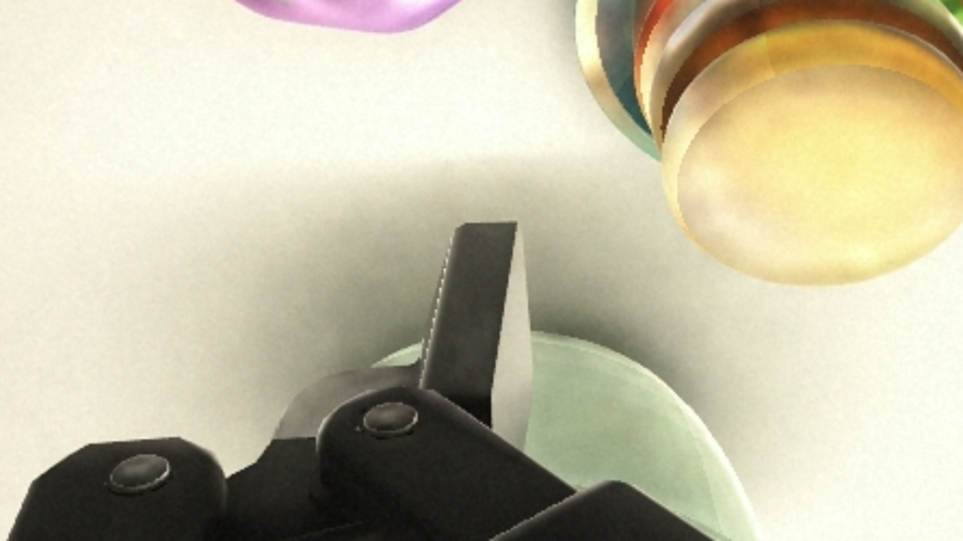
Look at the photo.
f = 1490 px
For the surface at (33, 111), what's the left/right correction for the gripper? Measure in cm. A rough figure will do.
18 centimetres left

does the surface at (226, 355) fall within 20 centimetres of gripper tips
no

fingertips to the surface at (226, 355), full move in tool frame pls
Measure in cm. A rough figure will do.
15 centimetres left, 13 centimetres down and 21 centimetres forward

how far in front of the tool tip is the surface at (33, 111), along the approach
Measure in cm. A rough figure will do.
roughly 18 centimetres

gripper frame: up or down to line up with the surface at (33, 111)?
down

